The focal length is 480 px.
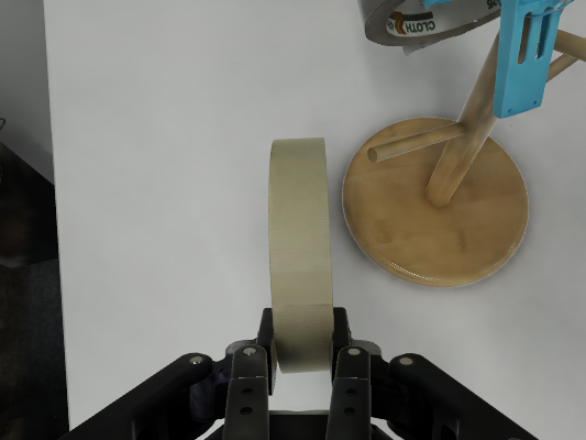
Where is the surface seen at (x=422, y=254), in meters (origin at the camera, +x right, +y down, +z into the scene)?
(0.109, 0.029, 0.394)

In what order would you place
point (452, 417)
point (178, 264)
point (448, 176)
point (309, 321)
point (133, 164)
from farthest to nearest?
point (133, 164) > point (178, 264) > point (448, 176) > point (309, 321) > point (452, 417)

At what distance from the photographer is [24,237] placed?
3.550ft

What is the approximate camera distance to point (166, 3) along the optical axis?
53.4 cm

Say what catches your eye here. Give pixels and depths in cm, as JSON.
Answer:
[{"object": "beige tape roll", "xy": [289, 204], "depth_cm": 18.9}, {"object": "wooden mug stand", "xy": [427, 207], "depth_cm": 41.0}, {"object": "blue clamp", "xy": [523, 77], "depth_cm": 19.6}]

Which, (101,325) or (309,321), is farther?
(101,325)

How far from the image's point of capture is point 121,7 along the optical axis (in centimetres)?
53.5

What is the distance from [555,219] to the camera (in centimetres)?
41.3

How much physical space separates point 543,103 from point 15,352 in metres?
1.202

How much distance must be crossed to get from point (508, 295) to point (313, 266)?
0.274 meters

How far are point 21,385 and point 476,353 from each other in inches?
43.14

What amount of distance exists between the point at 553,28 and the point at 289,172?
121mm

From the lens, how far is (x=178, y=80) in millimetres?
494

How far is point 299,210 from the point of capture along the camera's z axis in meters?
0.188

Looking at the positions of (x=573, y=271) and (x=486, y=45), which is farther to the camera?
(x=486, y=45)

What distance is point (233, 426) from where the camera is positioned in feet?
0.424

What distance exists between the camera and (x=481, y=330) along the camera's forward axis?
383mm

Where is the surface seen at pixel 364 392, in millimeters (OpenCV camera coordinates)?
(22, 52, 142)
